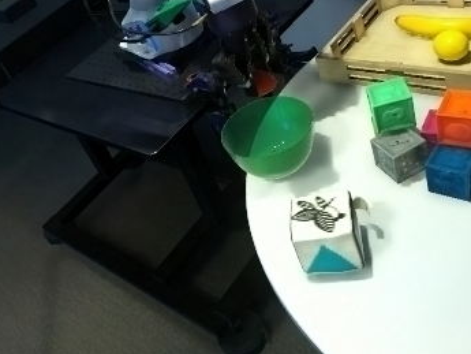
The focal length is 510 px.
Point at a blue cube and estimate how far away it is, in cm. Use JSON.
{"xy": [451, 175], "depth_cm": 67.5}
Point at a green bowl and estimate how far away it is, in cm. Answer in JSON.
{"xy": [257, 129], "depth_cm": 91.1}
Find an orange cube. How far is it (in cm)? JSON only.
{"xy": [463, 126], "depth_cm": 66.8}
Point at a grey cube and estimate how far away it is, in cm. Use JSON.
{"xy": [406, 156], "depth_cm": 73.0}
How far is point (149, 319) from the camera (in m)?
1.65
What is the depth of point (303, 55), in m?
1.12
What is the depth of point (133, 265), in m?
1.72
